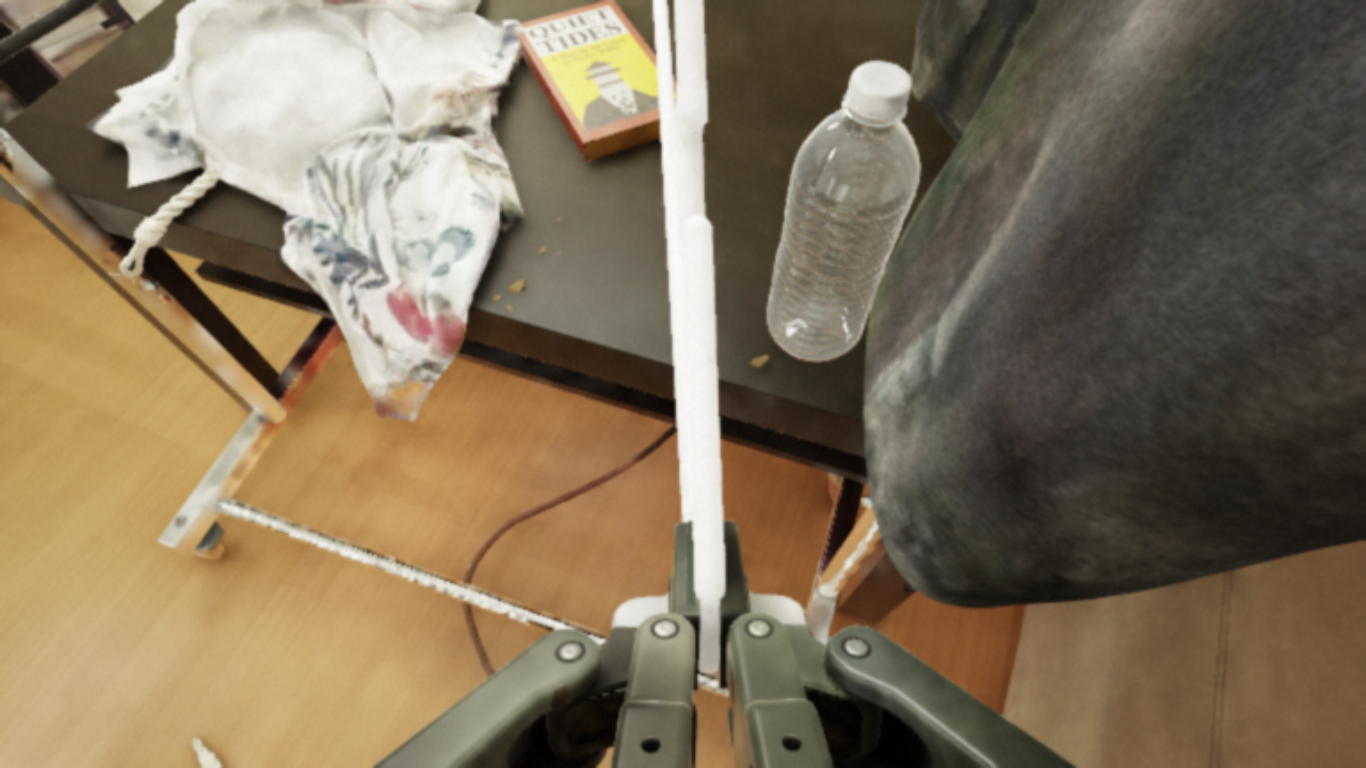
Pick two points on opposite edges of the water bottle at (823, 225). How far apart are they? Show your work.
Physical size ≈ 6.4 cm
Edges: (784, 218), (896, 240)
Apparent size = √((896 − 784)² + (240 − 218)²) = 114 px
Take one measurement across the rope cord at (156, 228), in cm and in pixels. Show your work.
Physical size ≈ 10.4 cm
Edges: (121, 271), (207, 169)
Apparent size = √((207 − 121)² + (271 − 169)²) = 133 px
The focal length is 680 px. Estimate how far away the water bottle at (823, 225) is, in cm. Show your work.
Distance = focal length × physical size ÷ apparent size = 680 × 6.4 ÷ 114 = 38.2 cm
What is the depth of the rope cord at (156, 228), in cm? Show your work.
Distance = focal length × physical size ÷ apparent size = 680 × 10.4 ÷ 133 = 53.2 cm
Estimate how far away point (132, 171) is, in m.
0.570
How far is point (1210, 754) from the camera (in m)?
0.370
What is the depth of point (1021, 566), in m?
0.212
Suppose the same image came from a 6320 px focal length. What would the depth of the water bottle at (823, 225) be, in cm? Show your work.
Distance = focal length × physical size ÷ apparent size = 6320 × 6.4 ÷ 114 = 354.8 cm
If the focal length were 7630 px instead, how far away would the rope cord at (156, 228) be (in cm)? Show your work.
Distance = focal length × physical size ÷ apparent size = 7630 × 10.4 ÷ 133 = 596.6 cm
